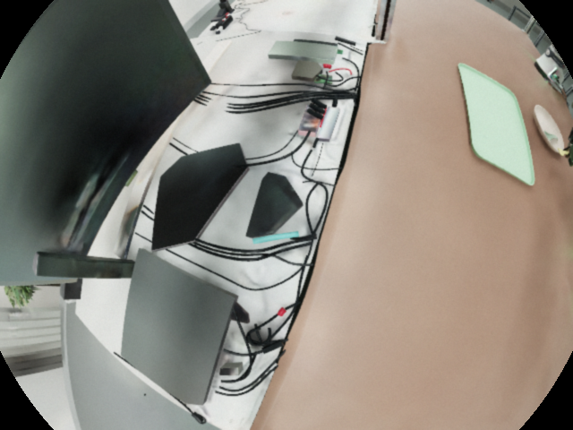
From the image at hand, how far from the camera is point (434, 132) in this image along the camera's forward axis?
1.333ft

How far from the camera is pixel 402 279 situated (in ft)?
1.175

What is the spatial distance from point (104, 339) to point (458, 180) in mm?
1062

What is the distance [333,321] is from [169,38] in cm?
54.9

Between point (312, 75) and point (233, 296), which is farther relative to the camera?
point (312, 75)

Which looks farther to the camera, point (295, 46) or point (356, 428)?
point (295, 46)

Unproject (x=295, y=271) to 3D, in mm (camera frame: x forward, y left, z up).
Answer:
(404, -16, -108)

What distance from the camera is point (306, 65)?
1.615 ft

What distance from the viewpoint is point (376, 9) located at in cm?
55.5

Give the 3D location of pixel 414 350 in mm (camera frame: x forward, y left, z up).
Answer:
(321, -254, -268)

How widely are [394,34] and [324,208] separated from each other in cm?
64.8

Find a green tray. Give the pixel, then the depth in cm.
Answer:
(491,107), 38.8 cm

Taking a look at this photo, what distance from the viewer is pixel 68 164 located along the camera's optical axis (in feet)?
0.628

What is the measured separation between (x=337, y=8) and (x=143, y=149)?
87.7cm

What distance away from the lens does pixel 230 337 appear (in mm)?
393

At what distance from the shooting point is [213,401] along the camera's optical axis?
1.185 feet

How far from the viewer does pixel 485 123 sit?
1.259ft

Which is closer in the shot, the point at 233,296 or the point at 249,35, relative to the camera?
the point at 233,296
